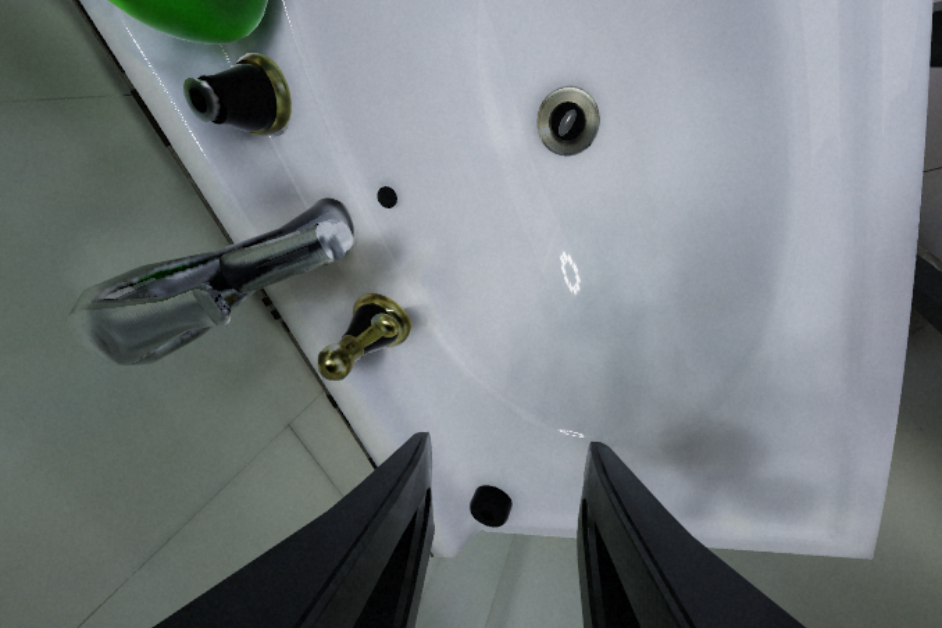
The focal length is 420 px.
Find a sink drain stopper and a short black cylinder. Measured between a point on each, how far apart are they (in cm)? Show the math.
Sink drain stopper: pixel (567, 110), depth: about 41.5 cm
Short black cylinder: pixel (492, 502), depth: about 50.6 cm
Offset across the image: about 43.6 cm
Depth offset = 50.6 - 41.5 = 9.1 cm
Total distance = sqrt(offset across the image^2 + depth offset^2) = sqrt(43.6^2 + 9.1^2) = 44.5 cm
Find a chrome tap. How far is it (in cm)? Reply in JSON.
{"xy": [206, 299], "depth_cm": 18.0}
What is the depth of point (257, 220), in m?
0.372
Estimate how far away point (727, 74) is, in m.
0.291
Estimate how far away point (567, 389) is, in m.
0.462
